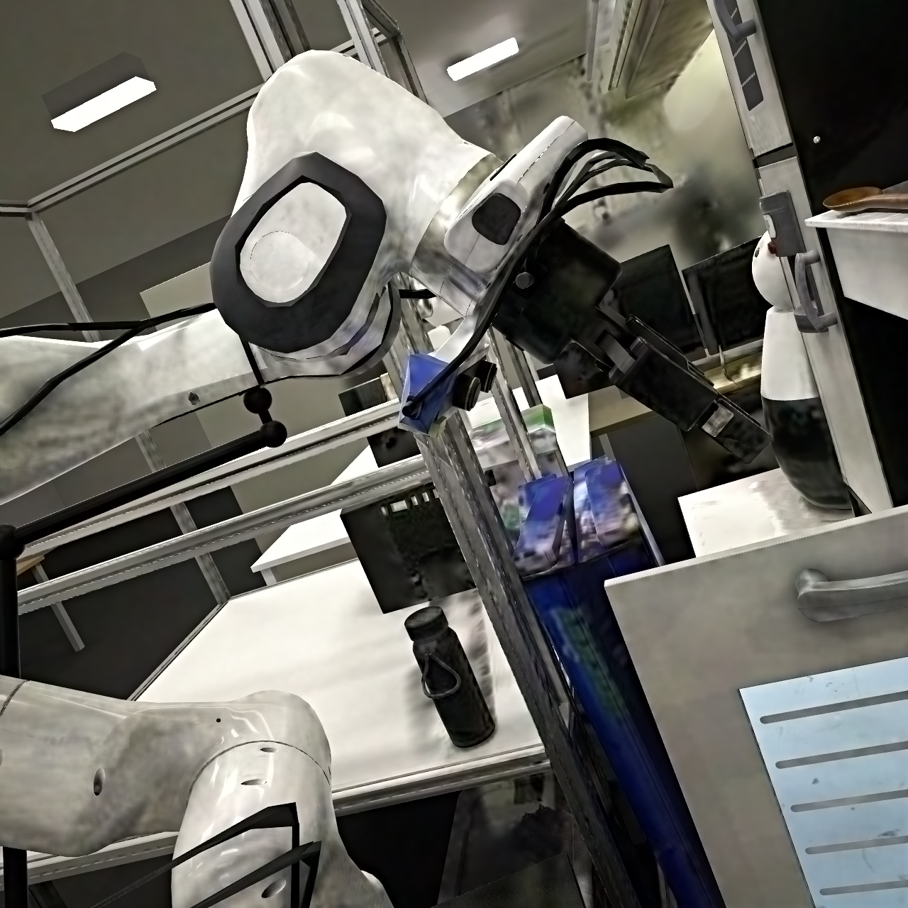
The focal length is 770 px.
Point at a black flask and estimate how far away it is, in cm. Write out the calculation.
Pixel: (448, 694)
Endpoints: (417, 610), (474, 745)
Apparent size = √((474 − 417)² + (745 − 610)²) = 147 px
Real size ≈ 24.7 cm
Depth = focal length × real size ÷ apparent size = 770 × 24.7 ÷ 147 = 129.4 cm
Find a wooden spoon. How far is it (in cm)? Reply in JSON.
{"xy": [855, 198], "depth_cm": 77.4}
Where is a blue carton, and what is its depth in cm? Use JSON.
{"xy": [628, 547], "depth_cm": 121.7}
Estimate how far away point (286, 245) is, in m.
0.422
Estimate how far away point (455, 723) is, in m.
1.298
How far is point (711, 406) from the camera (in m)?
0.437
